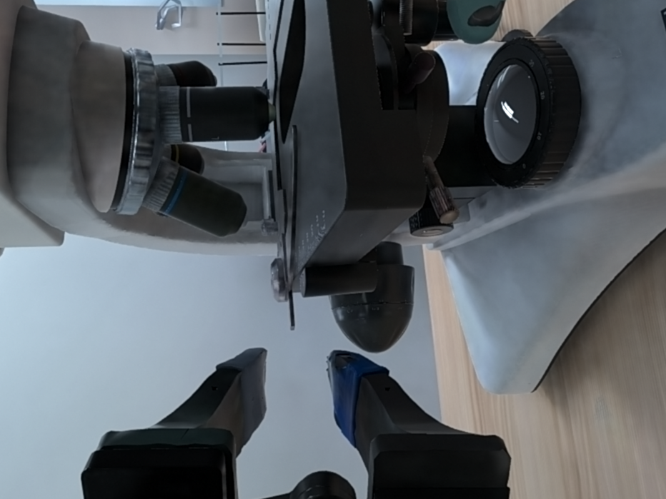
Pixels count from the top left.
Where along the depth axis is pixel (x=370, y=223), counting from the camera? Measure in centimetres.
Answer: Estimated at 12.5cm.
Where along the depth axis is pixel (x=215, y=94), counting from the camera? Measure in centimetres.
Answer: Estimated at 19.7cm.
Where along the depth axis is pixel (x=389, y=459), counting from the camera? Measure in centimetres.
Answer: Estimated at 11.5cm.
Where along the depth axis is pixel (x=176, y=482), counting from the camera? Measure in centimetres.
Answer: Estimated at 10.8cm.
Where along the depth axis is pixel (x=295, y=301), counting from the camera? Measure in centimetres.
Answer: Estimated at 140.0cm.
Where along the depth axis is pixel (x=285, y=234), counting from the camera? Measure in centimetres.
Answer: Estimated at 20.8cm.
